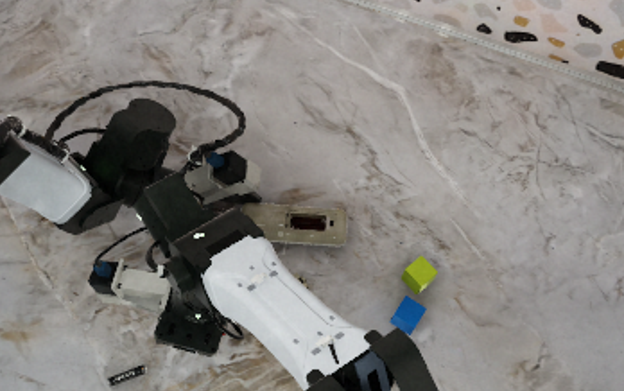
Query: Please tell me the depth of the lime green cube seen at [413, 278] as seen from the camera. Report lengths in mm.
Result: 1102 millimetres
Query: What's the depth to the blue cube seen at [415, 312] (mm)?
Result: 1080 millimetres
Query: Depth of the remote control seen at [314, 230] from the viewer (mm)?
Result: 1122 millimetres
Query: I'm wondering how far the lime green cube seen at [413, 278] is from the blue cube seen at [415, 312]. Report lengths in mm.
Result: 44 millimetres
